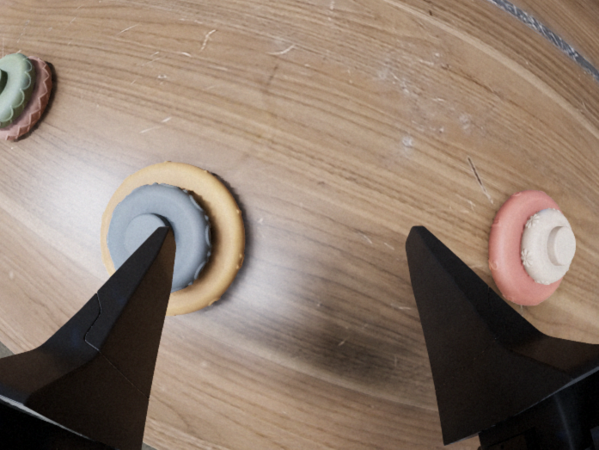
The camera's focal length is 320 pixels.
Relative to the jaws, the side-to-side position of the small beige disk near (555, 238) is 17cm right.
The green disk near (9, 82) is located 24cm from the end effector's fingertips.
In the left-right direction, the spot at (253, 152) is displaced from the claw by 2cm left.
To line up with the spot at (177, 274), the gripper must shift left.
